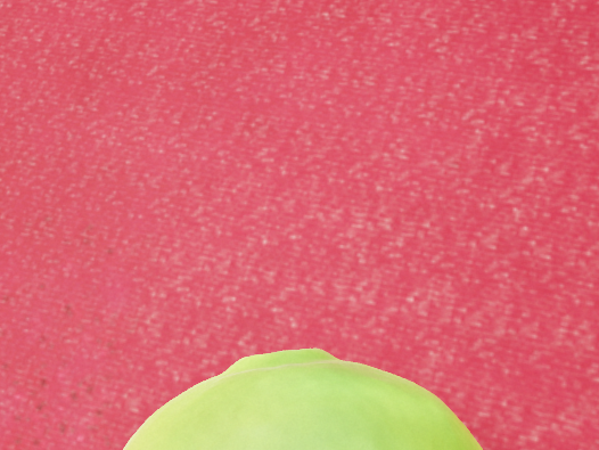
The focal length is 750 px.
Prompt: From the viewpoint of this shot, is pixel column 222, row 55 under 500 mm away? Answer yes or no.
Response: Yes.

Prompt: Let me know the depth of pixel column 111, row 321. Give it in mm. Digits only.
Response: 174

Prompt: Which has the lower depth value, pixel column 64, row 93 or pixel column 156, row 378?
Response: pixel column 156, row 378

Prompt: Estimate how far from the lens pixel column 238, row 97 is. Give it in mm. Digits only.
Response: 190

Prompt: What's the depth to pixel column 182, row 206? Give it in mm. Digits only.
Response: 182

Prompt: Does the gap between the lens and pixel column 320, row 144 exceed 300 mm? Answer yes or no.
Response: No.

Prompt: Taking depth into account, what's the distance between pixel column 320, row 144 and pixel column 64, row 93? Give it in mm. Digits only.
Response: 71

